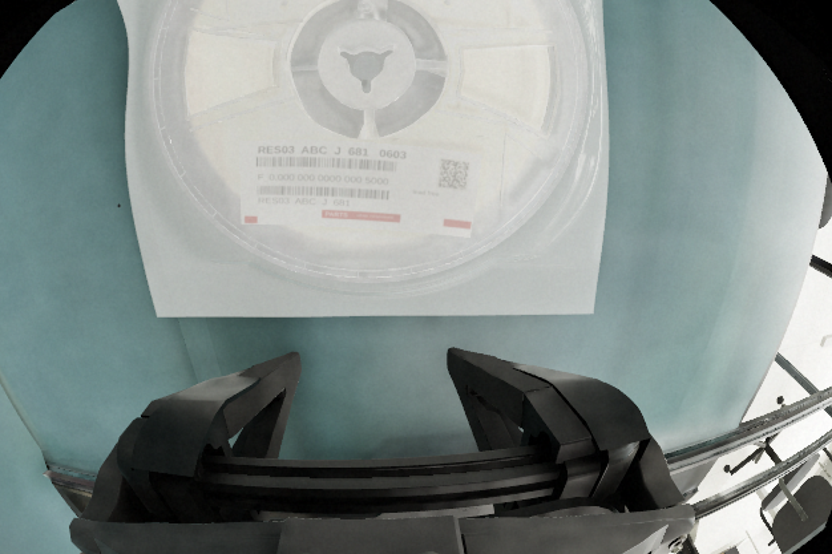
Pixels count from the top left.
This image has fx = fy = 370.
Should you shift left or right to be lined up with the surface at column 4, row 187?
left
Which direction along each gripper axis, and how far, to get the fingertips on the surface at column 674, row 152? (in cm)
15.4 to the right, then 10.5 up, then 2.3 forward
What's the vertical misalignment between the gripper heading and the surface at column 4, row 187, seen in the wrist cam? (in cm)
9.6 up
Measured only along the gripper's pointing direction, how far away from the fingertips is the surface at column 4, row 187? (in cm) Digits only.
1.9
